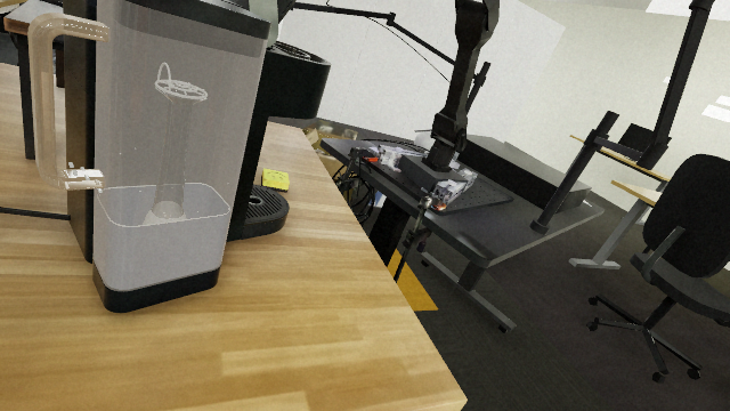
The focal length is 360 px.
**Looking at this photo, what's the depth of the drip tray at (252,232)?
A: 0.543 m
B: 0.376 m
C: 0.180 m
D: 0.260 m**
A

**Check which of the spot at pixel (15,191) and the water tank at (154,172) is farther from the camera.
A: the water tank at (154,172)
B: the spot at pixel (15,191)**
B

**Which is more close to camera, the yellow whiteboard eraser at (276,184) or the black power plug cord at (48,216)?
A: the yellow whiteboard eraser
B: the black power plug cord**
B

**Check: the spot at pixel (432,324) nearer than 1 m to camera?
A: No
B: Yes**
A

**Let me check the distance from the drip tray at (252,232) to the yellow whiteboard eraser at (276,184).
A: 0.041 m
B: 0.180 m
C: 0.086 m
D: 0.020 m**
B

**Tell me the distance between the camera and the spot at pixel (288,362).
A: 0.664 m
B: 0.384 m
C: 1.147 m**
B

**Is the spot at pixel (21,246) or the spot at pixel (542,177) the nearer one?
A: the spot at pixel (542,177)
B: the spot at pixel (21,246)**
B

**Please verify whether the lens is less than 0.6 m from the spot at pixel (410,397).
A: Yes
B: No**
A

